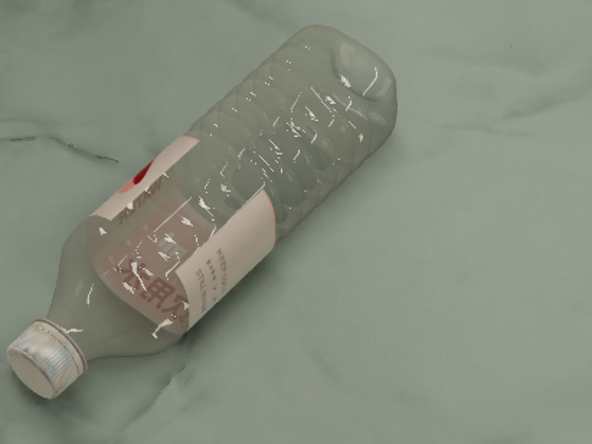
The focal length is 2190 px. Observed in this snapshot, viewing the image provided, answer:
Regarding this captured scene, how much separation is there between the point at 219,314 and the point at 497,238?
0.462 feet

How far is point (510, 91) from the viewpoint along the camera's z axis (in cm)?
110.9

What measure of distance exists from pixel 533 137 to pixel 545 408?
158mm

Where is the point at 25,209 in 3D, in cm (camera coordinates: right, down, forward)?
(-13.0, -0.6, 105.8)

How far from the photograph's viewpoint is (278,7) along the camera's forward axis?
114.1 centimetres

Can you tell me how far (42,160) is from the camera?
3.525 ft

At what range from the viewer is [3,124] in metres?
1.090

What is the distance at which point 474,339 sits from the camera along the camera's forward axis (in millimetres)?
1020

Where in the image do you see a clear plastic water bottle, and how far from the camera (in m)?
[180, 234], 0.977 m

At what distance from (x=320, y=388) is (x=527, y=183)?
0.159 m

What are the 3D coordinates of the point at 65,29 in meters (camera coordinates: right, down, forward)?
(-0.118, -0.099, 1.130)

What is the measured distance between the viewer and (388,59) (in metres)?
1.121

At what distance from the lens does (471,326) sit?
3.361ft

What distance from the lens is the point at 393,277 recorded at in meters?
1.038

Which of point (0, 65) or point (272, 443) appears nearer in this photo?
point (272, 443)

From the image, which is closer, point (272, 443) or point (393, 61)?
point (272, 443)

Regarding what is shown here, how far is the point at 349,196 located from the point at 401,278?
0.054m
